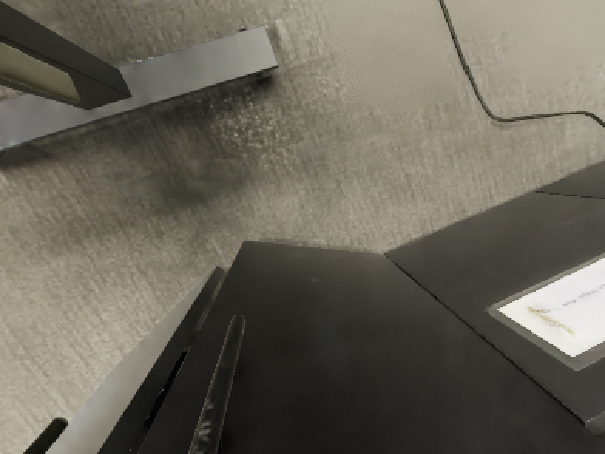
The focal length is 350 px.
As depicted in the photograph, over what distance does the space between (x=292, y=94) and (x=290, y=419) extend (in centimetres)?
74.1

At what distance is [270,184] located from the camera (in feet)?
2.848

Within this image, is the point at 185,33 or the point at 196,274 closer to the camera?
the point at 185,33

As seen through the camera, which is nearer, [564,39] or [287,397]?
[287,397]

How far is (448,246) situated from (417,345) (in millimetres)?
394

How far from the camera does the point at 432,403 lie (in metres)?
0.247

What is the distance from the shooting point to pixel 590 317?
0.324m

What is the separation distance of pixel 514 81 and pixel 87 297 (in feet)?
3.756

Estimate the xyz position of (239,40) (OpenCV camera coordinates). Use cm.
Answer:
(-10.1, -33.8, 73.4)

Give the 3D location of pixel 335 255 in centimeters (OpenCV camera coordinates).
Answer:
(7.7, 6.5, 73.1)

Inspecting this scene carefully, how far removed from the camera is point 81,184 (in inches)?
33.60

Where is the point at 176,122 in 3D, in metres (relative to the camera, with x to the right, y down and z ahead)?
(-0.249, -0.210, 0.842)

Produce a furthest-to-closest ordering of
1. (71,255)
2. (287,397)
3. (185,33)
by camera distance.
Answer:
(71,255) > (185,33) > (287,397)

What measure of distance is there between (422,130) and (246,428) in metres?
0.812

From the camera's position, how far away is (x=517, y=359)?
0.318 metres

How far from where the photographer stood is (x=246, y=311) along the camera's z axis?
40.3 centimetres

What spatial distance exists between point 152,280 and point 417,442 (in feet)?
2.608

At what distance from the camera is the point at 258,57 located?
2.423ft

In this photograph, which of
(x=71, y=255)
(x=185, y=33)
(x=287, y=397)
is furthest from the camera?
(x=71, y=255)

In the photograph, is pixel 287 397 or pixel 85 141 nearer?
pixel 287 397

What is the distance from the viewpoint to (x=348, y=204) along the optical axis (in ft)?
2.895

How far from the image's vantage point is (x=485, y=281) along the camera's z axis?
48.9 centimetres

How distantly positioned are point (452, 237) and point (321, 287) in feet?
1.229
